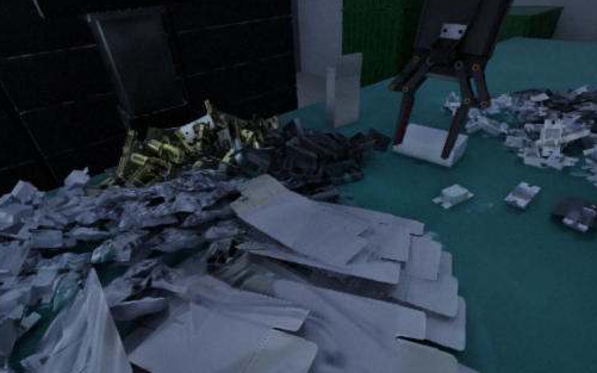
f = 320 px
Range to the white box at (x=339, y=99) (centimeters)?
70 cm.
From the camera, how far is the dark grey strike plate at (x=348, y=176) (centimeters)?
54 cm.
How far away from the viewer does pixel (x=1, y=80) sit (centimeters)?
104 cm.
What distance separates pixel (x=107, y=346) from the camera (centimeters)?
24 cm.
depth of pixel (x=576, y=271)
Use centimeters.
36 cm.
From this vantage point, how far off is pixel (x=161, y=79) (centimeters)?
79 cm.
